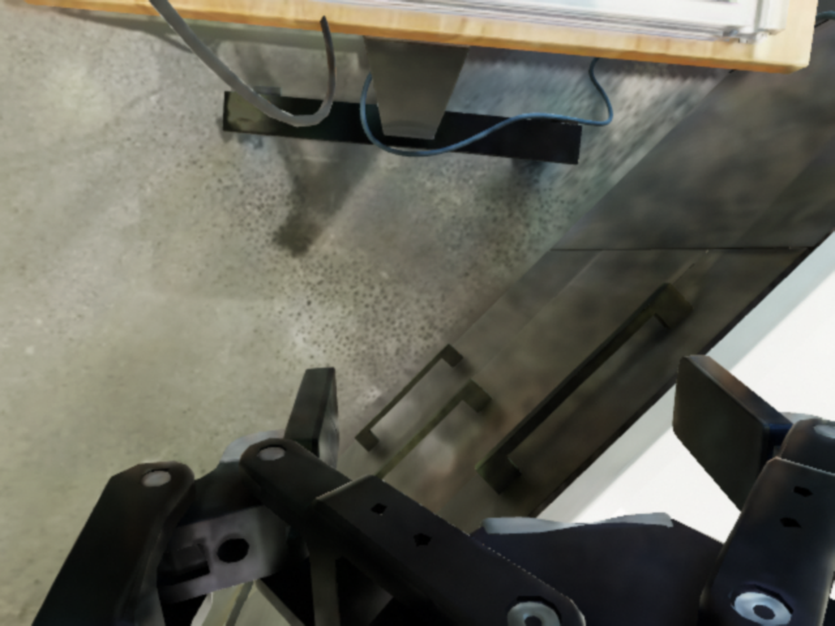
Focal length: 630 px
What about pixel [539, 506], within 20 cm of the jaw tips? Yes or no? No
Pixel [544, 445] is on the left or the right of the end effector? right
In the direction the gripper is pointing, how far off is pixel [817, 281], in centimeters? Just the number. 21.6
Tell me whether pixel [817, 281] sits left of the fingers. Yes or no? No
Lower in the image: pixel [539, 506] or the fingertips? Pixel [539, 506]
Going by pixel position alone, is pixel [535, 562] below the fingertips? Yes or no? Yes
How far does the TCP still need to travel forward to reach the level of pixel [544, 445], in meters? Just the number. 0.298
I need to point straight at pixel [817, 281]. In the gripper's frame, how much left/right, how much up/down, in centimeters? right: 23.8 and down: 3.8
